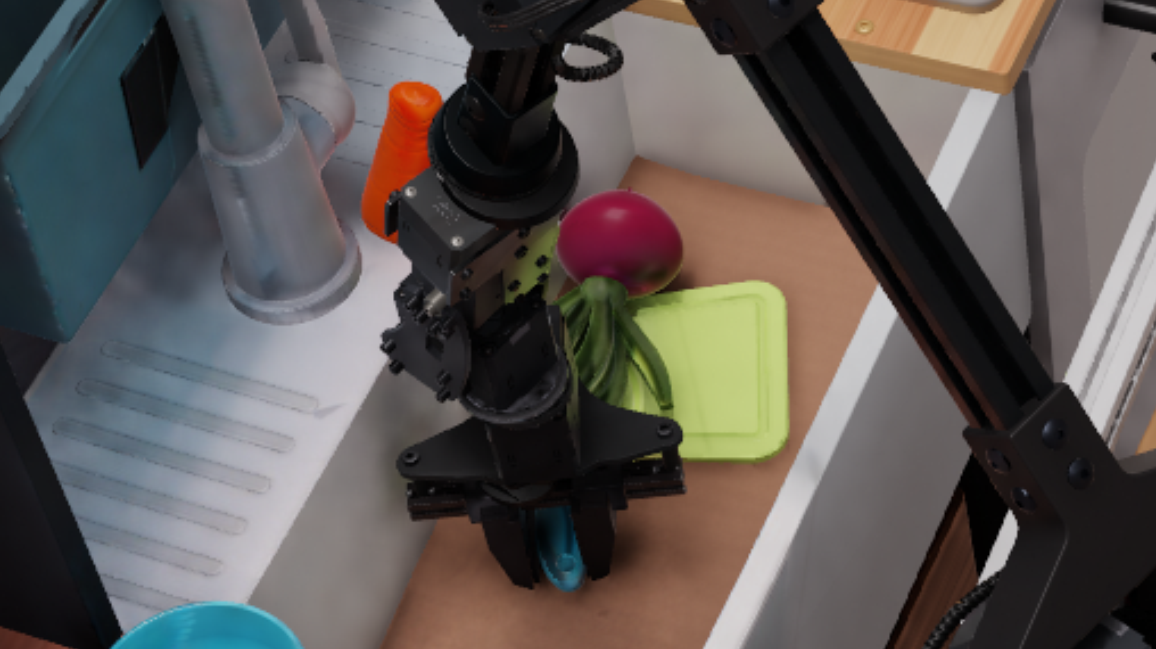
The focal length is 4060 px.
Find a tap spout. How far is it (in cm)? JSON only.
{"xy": [253, 110], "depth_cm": 136.1}
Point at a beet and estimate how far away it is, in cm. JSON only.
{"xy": [636, 256], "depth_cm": 150.4}
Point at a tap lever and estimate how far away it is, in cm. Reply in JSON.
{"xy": [331, 99], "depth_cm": 140.8}
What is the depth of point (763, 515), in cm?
146.7
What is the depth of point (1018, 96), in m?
1.484
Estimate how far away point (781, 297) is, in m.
1.523
